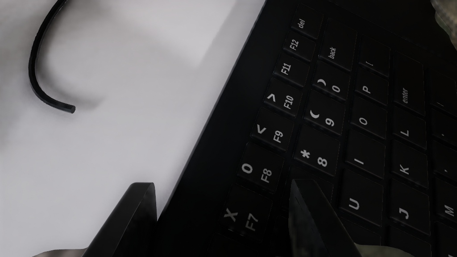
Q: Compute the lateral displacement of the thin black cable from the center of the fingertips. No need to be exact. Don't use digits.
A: Left by seven centimetres
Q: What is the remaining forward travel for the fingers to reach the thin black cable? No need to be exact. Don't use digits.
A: Four centimetres
